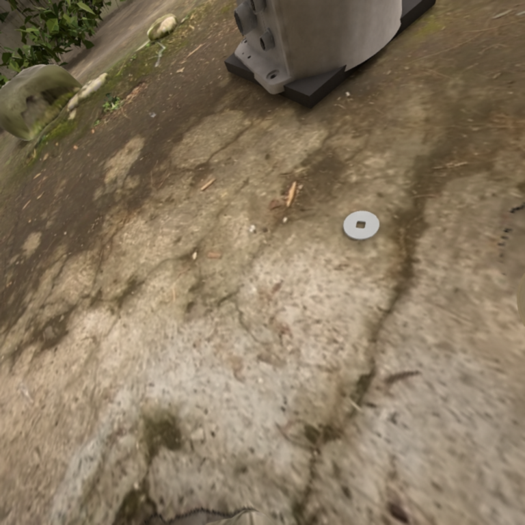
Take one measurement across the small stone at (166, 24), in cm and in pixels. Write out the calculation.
Actual size ≈ 8.1 cm
Edge pixels: (147, 35), (177, 19)
Apparent size = √((177 − 147)² + (35 − 19)²) = 34 px
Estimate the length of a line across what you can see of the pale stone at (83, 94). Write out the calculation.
Actual size ≈ 12.9 cm
Edge pixels: (69, 109), (106, 72)
Apparent size = √((106 − 69)² + (109 − 72)²) = 52 px
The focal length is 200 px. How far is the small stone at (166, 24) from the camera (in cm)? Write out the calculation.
Distance from the camera = focal length × actual size ÷ apparent size = 200 × 8.1 ÷ 34 = 47.6 cm
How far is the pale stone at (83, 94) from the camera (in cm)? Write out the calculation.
Distance from the camera = focal length × actual size ÷ apparent size = 200 × 12.9 ÷ 52 = 49.6 cm
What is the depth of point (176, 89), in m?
0.365
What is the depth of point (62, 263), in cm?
27.8
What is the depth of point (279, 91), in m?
0.234
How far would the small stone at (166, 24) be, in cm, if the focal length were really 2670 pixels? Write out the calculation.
Distance from the camera = focal length × actual size ÷ apparent size = 2670 × 8.1 ÷ 34 = 636.1 cm
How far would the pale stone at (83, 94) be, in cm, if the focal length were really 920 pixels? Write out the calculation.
Distance from the camera = focal length × actual size ÷ apparent size = 920 × 12.9 ÷ 52 = 228.2 cm
